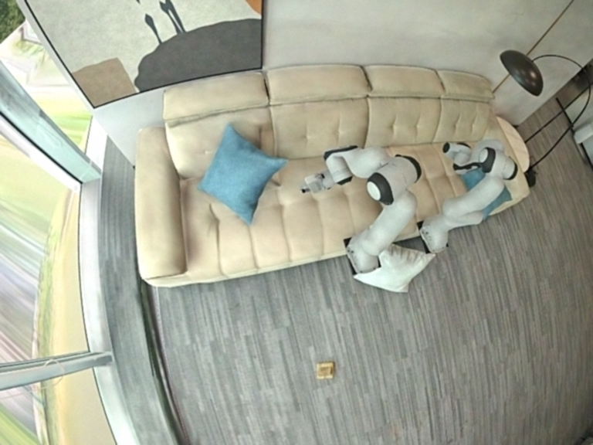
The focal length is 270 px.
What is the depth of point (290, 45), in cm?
123.8
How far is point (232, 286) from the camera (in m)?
1.764
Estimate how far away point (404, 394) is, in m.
1.633
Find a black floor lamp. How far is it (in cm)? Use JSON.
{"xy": [528, 71], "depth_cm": 104.3}
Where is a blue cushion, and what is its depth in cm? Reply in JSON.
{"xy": [251, 170], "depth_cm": 126.7}
